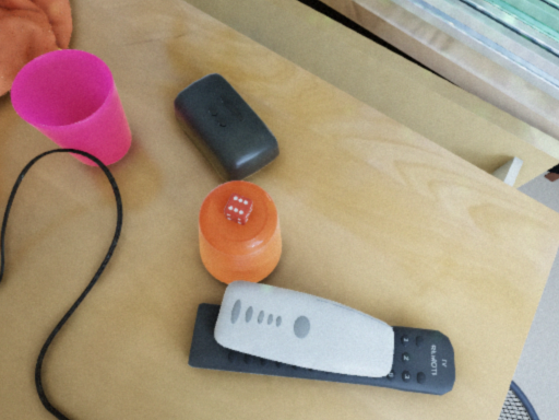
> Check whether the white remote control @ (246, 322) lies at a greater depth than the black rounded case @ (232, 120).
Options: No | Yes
No
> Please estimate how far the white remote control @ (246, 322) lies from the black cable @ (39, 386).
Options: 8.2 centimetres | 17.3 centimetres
17.3 centimetres
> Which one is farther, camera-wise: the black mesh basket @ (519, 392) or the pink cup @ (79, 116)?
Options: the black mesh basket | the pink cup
the black mesh basket
